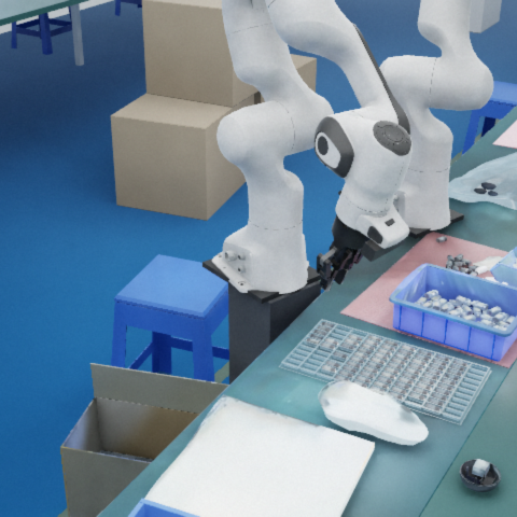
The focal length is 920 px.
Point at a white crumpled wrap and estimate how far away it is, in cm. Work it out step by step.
Pixel: (387, 420)
Edges: (317, 396), (426, 428)
Span in pixels = √((426 − 317)² + (428 − 396)²) = 114 px
True span ≈ 18.4 cm
Depth = focal length × true span / span in pixels = 920 × 18.4 / 114 = 148.5 cm
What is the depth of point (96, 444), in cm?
207.9
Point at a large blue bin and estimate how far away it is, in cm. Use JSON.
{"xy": [506, 295], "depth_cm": 178.0}
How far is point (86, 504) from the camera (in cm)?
194.8
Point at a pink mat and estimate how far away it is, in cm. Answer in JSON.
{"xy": [372, 308], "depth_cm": 183.6}
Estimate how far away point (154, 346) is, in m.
2.851
